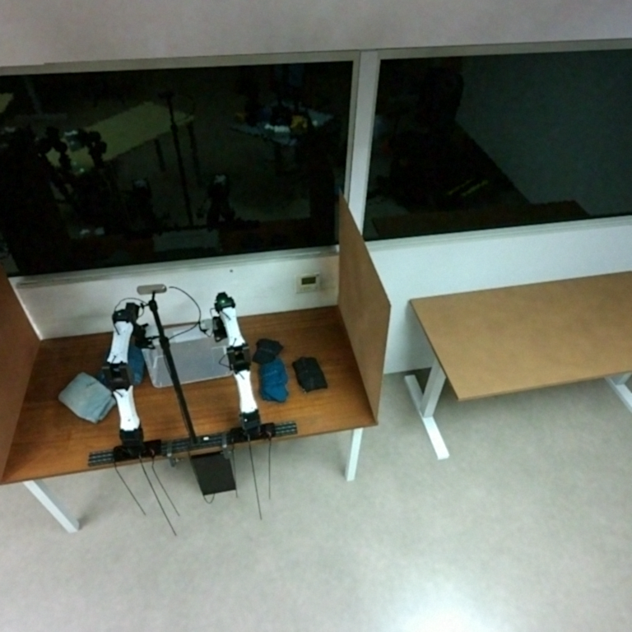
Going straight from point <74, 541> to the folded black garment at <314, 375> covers 1.57 metres.
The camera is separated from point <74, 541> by 2.51 metres.
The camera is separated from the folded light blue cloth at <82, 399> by 2.21 metres.
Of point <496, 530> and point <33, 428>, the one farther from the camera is point <496, 530>.
